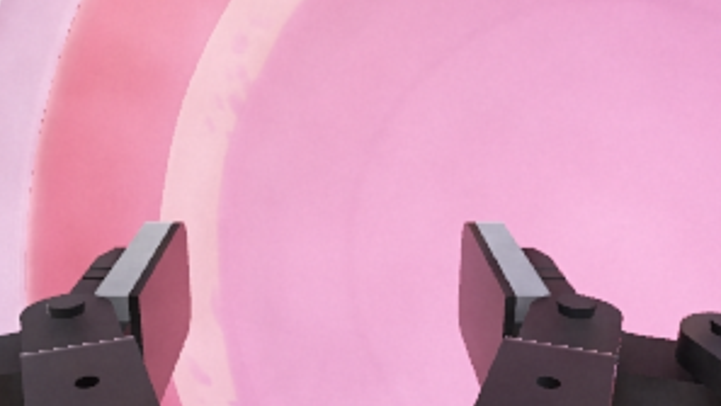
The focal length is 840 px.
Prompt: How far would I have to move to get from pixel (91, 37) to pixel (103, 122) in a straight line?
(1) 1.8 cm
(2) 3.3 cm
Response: (2) 3.3 cm

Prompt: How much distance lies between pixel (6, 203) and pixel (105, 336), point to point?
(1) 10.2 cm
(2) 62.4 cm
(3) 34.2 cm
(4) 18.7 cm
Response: (4) 18.7 cm

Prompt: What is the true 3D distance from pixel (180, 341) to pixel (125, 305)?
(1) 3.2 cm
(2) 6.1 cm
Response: (1) 3.2 cm

